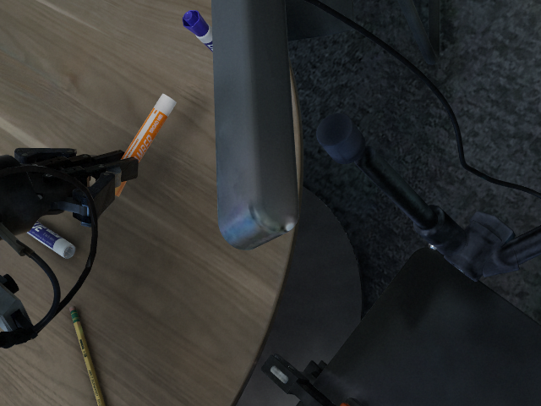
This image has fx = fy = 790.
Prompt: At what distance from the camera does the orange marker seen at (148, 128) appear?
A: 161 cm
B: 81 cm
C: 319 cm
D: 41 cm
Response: B

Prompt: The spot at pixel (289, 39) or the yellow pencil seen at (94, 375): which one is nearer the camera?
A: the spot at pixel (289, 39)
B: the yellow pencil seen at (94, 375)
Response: B

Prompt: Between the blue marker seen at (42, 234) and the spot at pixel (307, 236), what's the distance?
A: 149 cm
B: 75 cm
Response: B

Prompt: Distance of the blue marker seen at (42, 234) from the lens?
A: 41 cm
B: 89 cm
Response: B

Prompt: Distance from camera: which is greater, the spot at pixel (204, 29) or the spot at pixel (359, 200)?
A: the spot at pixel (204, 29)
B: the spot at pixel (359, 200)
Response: B

